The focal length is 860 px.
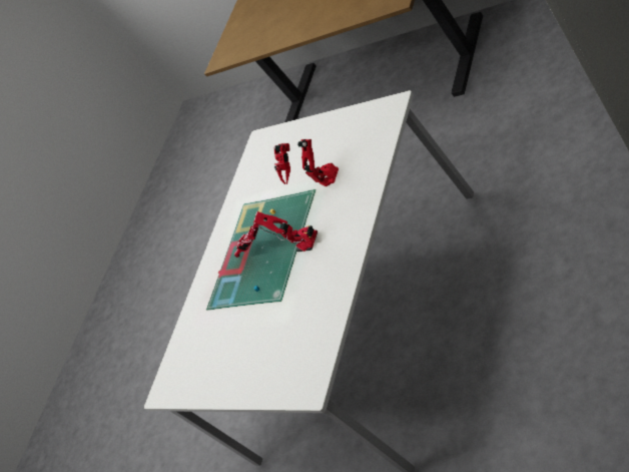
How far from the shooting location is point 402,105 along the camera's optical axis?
396.5cm

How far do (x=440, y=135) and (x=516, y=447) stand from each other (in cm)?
197.7

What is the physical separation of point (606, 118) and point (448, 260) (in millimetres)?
1034

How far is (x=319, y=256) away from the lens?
3704 mm

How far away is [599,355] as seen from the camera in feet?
11.537

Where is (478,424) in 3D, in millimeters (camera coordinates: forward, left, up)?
(3662, -696, -800)

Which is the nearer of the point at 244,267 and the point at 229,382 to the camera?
the point at 229,382

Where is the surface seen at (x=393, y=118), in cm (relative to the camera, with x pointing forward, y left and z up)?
(394.9, -36.0, 53.7)

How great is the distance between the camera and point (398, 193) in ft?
15.724

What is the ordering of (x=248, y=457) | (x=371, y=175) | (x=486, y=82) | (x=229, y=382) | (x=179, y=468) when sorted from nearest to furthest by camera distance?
(x=229, y=382) → (x=371, y=175) → (x=248, y=457) → (x=179, y=468) → (x=486, y=82)

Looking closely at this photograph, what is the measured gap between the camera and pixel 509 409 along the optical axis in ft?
11.864

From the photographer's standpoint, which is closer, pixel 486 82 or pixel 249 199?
pixel 249 199

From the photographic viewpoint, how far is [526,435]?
137.90 inches

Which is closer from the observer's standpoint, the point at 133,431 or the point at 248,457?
the point at 248,457

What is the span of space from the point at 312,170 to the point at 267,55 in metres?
1.399

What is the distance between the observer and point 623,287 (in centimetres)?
363.1

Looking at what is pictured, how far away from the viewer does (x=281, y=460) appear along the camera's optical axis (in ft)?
13.718

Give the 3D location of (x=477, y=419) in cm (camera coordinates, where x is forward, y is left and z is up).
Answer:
(367.8, -69.5, -78.2)

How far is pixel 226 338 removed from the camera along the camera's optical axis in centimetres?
374.9

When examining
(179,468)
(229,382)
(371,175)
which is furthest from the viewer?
(179,468)

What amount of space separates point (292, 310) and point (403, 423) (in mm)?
780

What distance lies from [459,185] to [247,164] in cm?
108.6

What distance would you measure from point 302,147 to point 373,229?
21.77 inches
